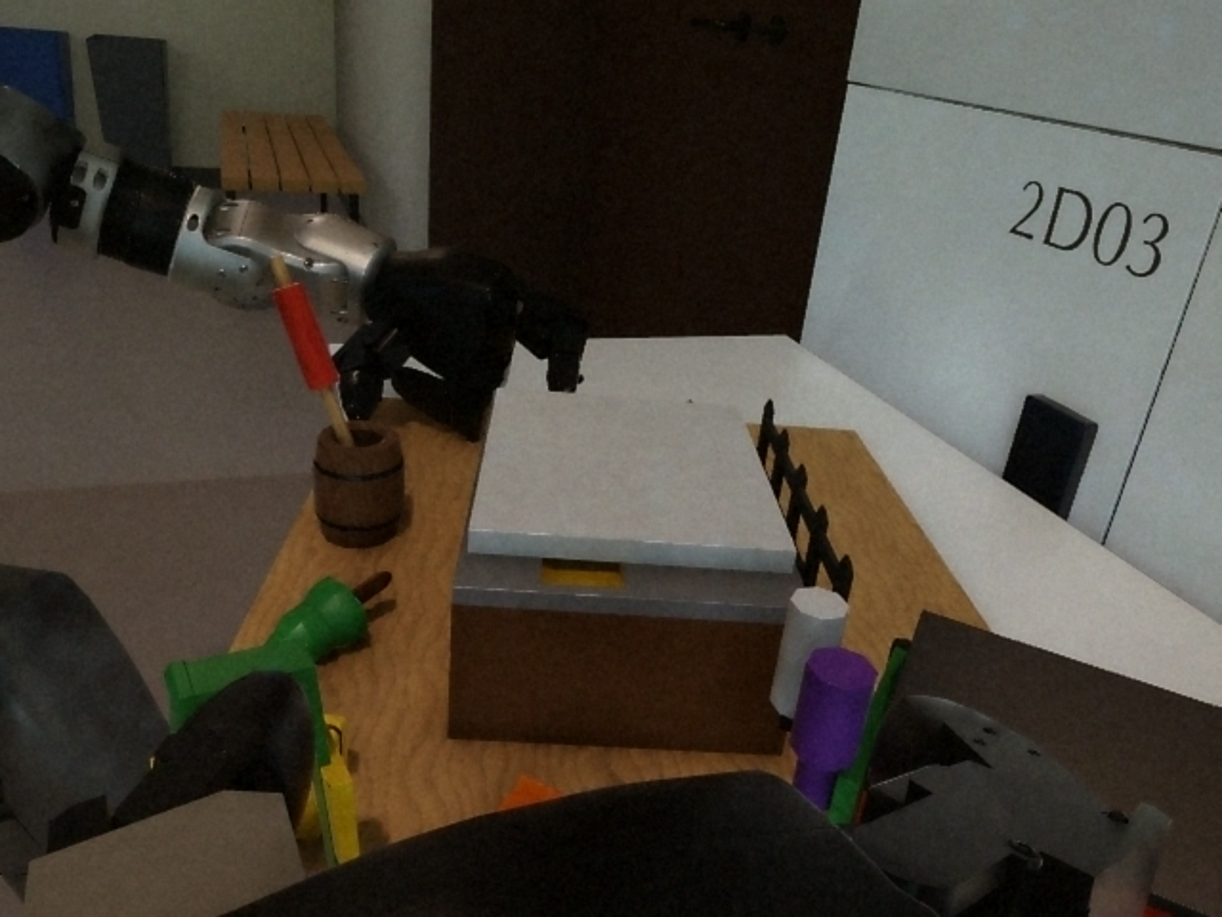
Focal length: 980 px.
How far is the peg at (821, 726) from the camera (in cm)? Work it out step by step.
True span ≈ 1.4 cm
Opposite edges: (794, 719), (860, 736)
Span in pixels = √((860 - 794)² + (736 - 719)²) = 68 px
Distance = focal length × true span / span in pixels = 980 × 1.4 / 68 = 20.2 cm
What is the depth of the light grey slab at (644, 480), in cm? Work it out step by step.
True span ≈ 11.7 cm
Opposite edges: (481, 470), (771, 488)
Span in pixels = √((771 - 481)² + (488 - 470)²) = 291 px
Distance = focal length × true span / span in pixels = 980 × 11.7 / 291 = 39.4 cm
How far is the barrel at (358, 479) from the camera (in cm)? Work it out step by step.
True span ≈ 6.2 cm
Opposite edges: (358, 420), (358, 548)
Span in pixels = 548 - 420 = 128 px
Distance = focal length × true span / span in pixels = 980 × 6.2 / 128 = 47.5 cm
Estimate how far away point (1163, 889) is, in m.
0.180
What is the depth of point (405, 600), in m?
0.434
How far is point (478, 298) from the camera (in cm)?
55.8
